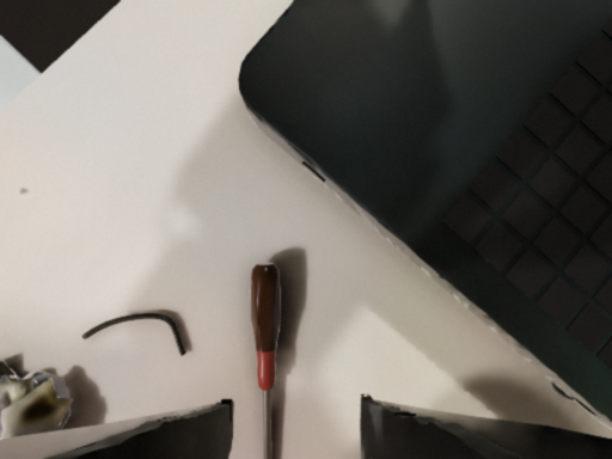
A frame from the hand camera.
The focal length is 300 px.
Has the bent black wire at (157, 316) got more than 100 mm of space between it and the camera? (yes/no)

yes

Tell me which of the point at (251, 98) and the point at (213, 389) is more distant from the lens.

the point at (213, 389)

How far is the point at (391, 342) from where the picture was taken (millimetres)?

162 mm

